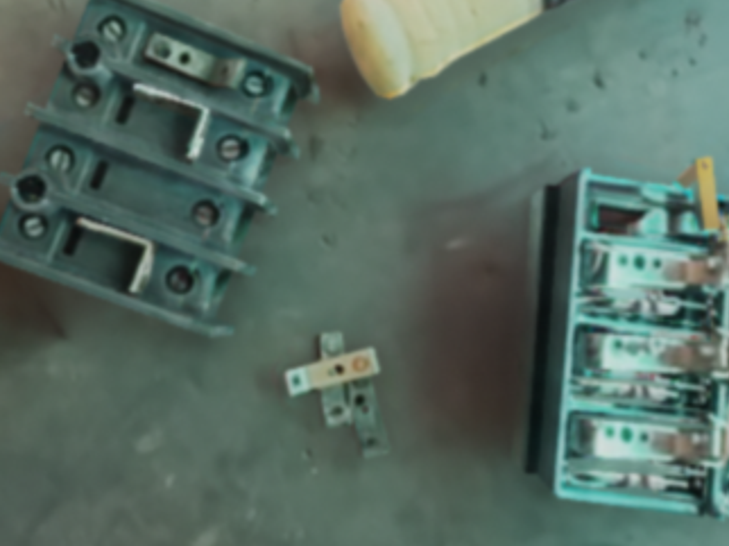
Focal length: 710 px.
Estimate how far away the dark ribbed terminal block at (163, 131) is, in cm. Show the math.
Actual size ≈ 8.4 cm
Opposite edges: (98, 296), (207, 23)
Size in the image = √((207 - 98)² + (296 - 23)²) = 294 px
Distance from the camera = focal length × actual size / size in the image = 710 × 8.4 / 294 = 20.3 cm
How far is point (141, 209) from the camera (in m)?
0.21
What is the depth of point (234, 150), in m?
0.21
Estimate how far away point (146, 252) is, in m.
0.20
